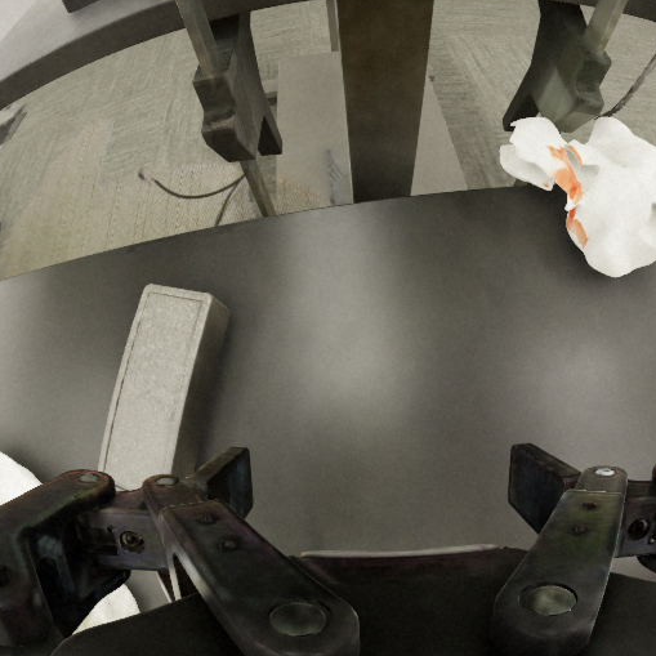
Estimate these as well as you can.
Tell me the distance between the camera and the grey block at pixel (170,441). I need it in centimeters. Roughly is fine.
19
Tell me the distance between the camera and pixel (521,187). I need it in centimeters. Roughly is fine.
24
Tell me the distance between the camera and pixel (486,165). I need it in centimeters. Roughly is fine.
107
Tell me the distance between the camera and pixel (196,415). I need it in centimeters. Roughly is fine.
21
